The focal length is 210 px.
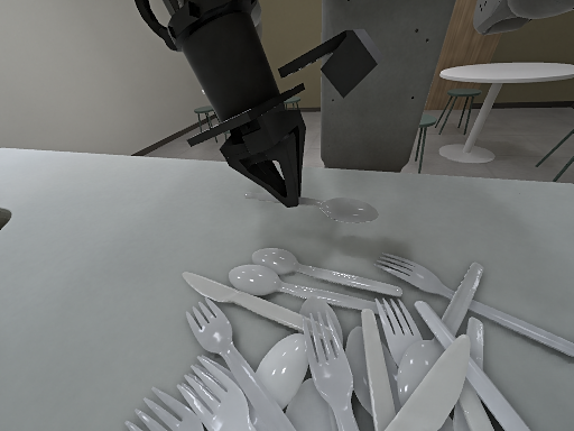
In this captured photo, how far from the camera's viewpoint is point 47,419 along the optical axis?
0.470ft

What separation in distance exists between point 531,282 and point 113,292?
39.6cm

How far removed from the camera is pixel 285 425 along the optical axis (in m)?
0.12

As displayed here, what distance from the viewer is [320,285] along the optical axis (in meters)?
0.20

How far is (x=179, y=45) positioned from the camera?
154 mm

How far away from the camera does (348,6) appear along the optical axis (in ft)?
1.04

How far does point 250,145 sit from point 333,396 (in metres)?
0.17

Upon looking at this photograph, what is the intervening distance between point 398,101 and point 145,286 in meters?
0.47

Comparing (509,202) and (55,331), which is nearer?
(55,331)

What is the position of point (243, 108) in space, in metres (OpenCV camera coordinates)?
(-0.032, -0.080, 0.157)

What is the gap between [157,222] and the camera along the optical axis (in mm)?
304

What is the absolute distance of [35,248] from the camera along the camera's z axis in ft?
0.93

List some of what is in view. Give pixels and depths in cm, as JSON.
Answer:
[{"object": "white plastic knife", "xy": [438, 383], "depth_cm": 12.5}]

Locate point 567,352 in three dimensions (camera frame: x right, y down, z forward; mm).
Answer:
(183, 90, 138)

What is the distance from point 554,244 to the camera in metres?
0.21

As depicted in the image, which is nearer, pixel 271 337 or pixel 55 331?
pixel 271 337

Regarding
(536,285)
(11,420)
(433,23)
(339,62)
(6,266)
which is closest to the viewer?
(339,62)

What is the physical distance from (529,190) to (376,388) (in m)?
0.34
